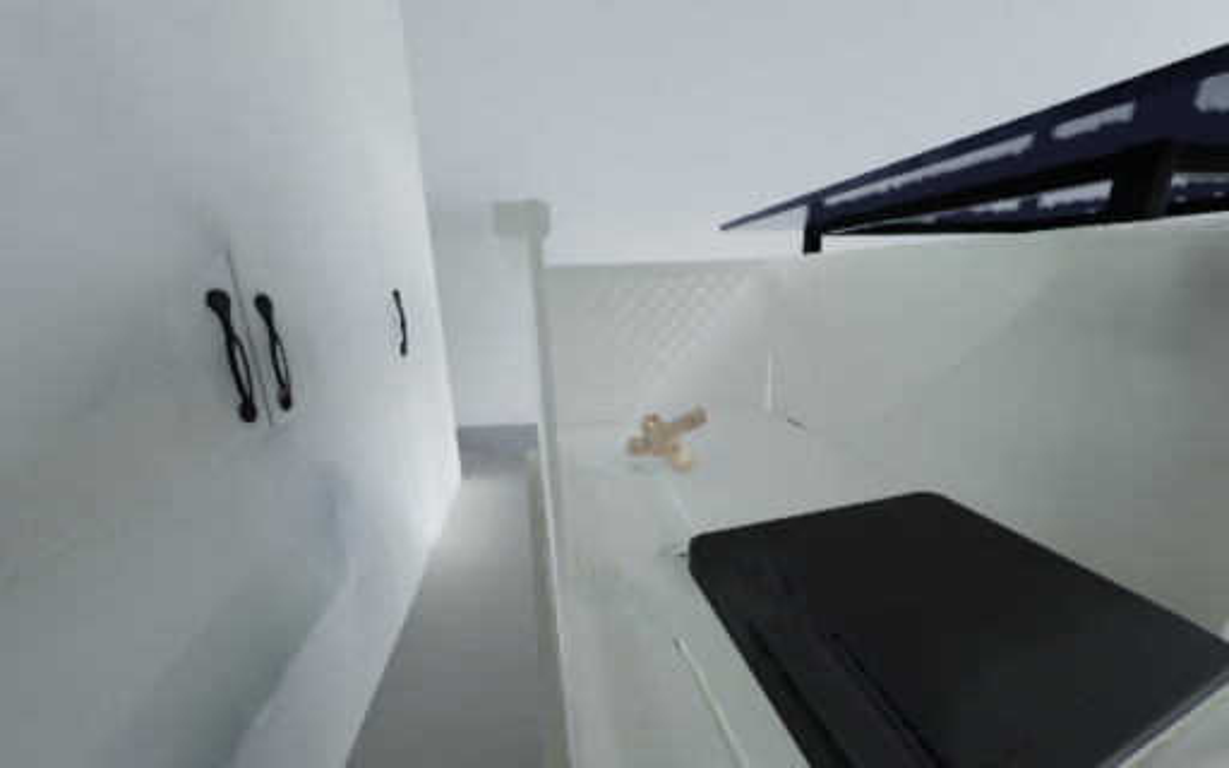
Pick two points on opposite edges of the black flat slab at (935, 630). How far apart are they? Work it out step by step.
Physical span ≈ 21.6 cm
Edges: (724, 630), (1209, 630)
Span in the image = 1209 - 724 = 485 px
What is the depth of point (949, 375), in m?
0.307
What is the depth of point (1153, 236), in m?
0.200
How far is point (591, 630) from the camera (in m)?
0.211
